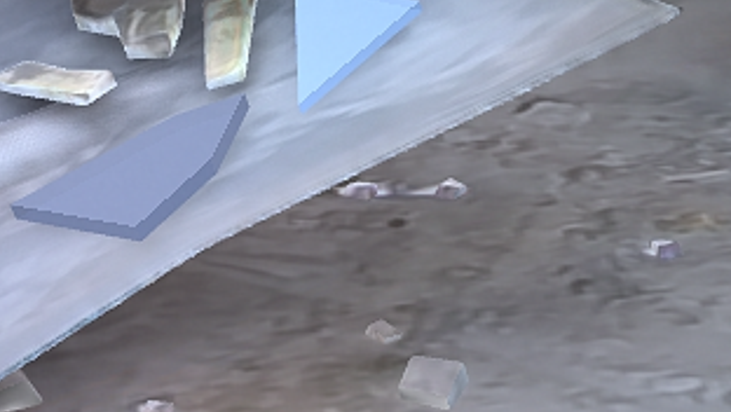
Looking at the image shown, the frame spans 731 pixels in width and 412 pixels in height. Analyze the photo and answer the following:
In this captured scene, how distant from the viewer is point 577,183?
1.28 metres

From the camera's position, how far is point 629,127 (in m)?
1.32

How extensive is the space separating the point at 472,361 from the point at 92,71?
148mm

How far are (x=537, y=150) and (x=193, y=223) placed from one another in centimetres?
19.3

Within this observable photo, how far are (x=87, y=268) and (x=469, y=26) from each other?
5.51 inches

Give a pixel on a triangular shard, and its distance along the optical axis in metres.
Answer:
(345, 15), 1.216 metres

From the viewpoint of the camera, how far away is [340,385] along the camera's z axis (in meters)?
1.15

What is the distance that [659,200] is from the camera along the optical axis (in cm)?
127.1

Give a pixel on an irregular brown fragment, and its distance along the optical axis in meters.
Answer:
[155, 33], 1.224 meters

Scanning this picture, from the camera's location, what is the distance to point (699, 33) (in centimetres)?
140.1

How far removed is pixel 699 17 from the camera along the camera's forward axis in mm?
1415

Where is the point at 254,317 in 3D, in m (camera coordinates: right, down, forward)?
(-0.032, 0.033, 1.193)

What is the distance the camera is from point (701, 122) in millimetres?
1328

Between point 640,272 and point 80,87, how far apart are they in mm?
175

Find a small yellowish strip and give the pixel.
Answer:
(226,3)

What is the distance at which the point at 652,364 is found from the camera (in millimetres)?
1164

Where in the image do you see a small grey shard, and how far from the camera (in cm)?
[190, 160], 116.7 cm

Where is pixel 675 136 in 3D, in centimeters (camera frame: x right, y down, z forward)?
(9.9, -2.2, 131.7)
